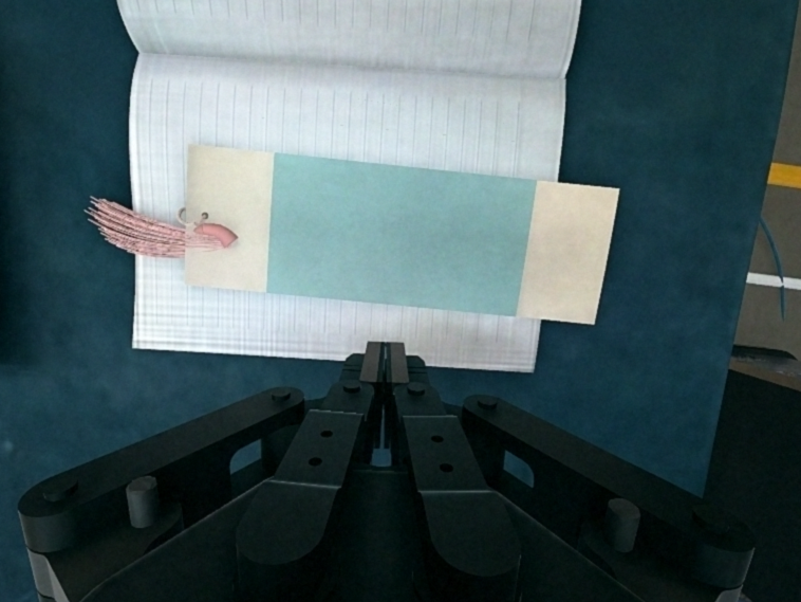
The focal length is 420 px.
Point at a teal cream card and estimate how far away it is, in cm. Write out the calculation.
Pixel: (505, 262)
Edges: (95, 204), (607, 256)
Apparent size = √((607 - 95)² + (256 - 204)²) = 515 px
Actual size ≈ 25.7 cm
Distance = focal length · actual size / apparent size = 420 · 25.7 / 515 = 21.0 cm
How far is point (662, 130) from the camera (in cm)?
21.4
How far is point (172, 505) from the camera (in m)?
0.082
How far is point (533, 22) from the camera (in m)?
0.195
